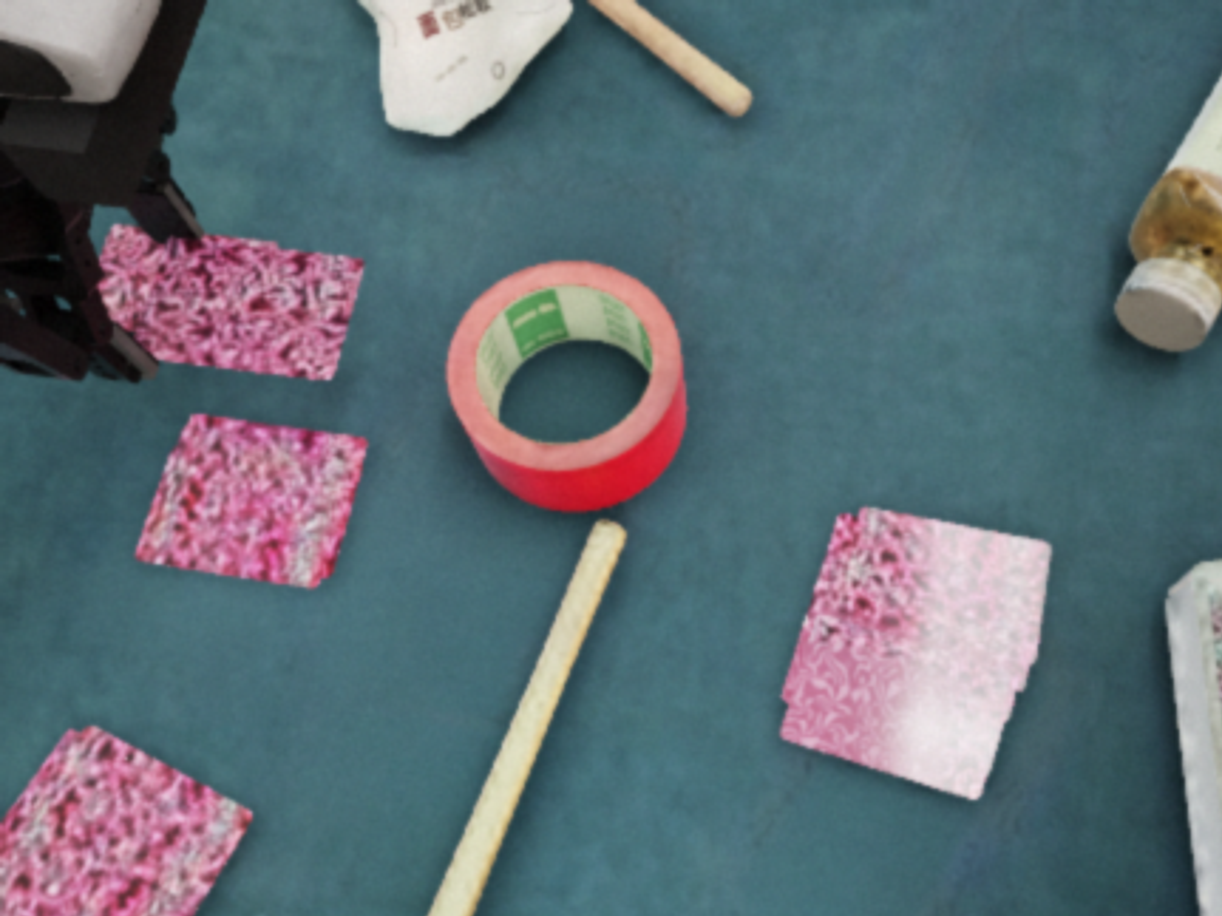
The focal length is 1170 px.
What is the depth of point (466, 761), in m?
0.495
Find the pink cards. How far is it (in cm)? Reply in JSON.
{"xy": [114, 863], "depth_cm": 48.1}
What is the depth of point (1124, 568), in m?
0.518
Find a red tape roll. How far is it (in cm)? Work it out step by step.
Pixel: (636, 449)
Endpoints: (567, 260), (567, 509)
Size in the image = 509 - 260 = 249 px
Real size ~ 10.9 cm
Depth = focal length * real size / size in the image = 1170 * 10.9 / 249 = 51.2 cm
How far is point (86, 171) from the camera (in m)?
0.319
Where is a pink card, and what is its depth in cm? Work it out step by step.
Pixel: (194, 279)
Endpoints: (147, 295), (348, 320)
Size in the image = sqrt((348 - 147)**2 + (320 - 295)**2) = 203 px
Real size ~ 8.5 cm
Depth = focal length * real size / size in the image = 1170 * 8.5 / 203 = 49.0 cm
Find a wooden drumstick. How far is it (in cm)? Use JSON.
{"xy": [562, 633], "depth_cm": 49.6}
